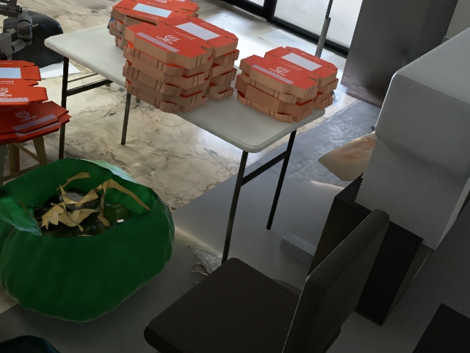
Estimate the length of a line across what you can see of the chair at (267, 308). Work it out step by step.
True size ≈ 65.1 cm
Edge pixels: (153, 347), (368, 275)
Size in pixels = √((368 − 153)² + (347 − 275)²) = 227 px
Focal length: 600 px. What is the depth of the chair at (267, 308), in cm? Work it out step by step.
Distance from the camera = focal length × true size / size in pixels = 600 × 65.1 / 227 = 172.1 cm
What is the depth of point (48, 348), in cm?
207.6
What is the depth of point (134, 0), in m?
2.927
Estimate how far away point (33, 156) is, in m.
2.891
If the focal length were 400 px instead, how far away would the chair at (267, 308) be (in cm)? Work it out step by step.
Distance from the camera = focal length × true size / size in pixels = 400 × 65.1 / 227 = 114.7 cm
